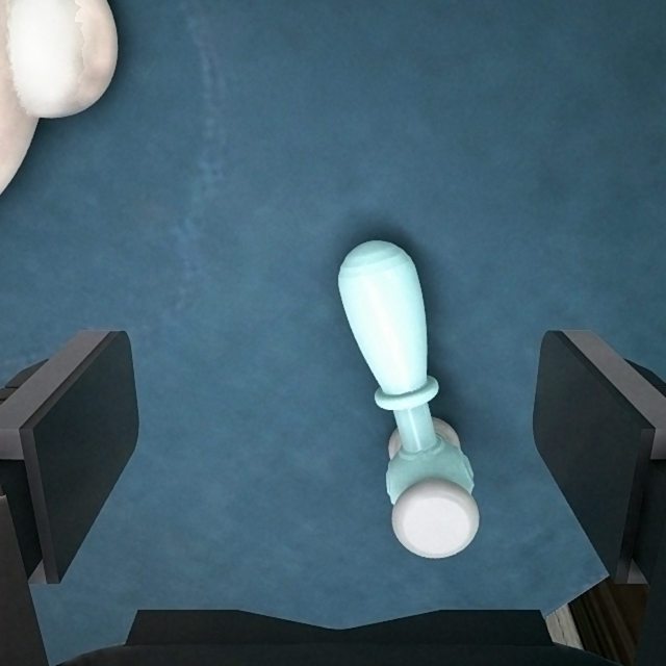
How far do the fingertips need to slide left or right to match up with pixel x=665, y=273? For pixel x=665, y=273: 14.2 centimetres right.
Give the two-axis move, ignoring depth, that centers the gripper on pixel x=250, y=21. That's 3.0 centimetres left and 7.0 centimetres up.
Can you tell how far the mint green toy hammer at x=445, y=474 is from the camera? I'd say 27.5 centimetres.
